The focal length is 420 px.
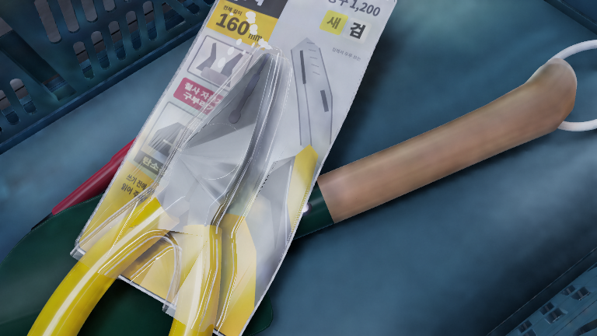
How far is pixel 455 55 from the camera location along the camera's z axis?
181 mm

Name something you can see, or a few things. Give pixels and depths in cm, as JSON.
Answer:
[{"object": "yellow handled pliers", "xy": [265, 91], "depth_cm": 14.5}, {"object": "hand trowel", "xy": [497, 119], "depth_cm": 13.5}]

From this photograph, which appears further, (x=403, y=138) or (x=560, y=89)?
(x=403, y=138)

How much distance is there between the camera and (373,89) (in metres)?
0.180

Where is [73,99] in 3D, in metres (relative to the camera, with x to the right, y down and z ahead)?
(-0.106, -0.032, 0.200)

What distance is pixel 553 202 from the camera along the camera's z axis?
0.147 metres

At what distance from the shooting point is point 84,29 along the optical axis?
178 mm

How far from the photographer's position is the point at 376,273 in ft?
0.479

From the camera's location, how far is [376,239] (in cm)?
15.1

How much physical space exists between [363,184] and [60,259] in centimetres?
11.0

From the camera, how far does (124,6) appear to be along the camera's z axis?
18.1cm

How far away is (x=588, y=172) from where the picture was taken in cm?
15.0

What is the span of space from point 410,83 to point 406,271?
79 millimetres

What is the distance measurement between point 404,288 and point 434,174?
0.039m

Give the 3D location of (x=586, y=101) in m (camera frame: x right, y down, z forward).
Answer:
(0.110, -0.025, 0.162)

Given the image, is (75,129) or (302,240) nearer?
(302,240)

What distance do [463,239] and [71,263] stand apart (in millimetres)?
138

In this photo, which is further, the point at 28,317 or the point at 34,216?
the point at 34,216
